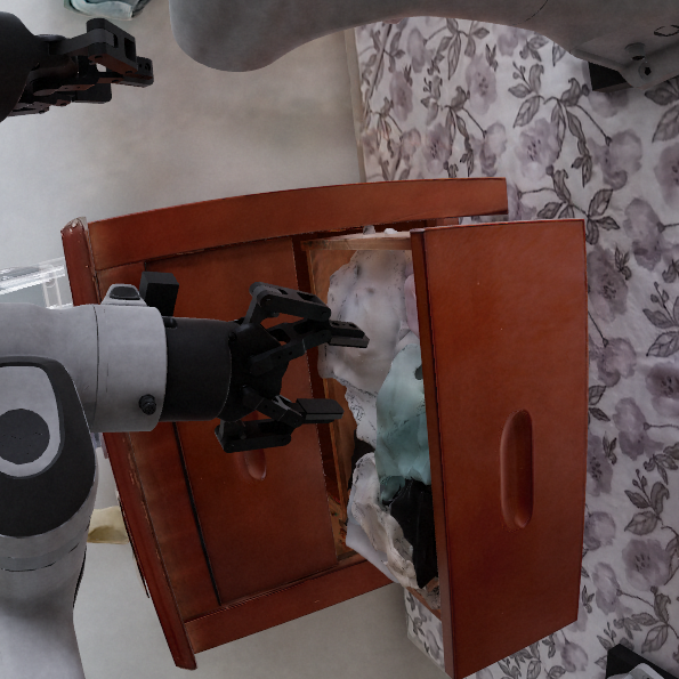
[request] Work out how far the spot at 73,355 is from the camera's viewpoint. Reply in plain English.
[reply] The distance between the lens and the spot at 73,355 is 36.2 cm.
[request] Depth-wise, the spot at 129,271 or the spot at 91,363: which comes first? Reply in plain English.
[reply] Weighing the spot at 129,271 against the spot at 91,363 for camera distance, the nearer is the spot at 91,363.
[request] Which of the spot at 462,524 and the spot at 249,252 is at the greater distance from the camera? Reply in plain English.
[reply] Of the spot at 462,524 and the spot at 249,252, the more remote from the camera is the spot at 249,252.
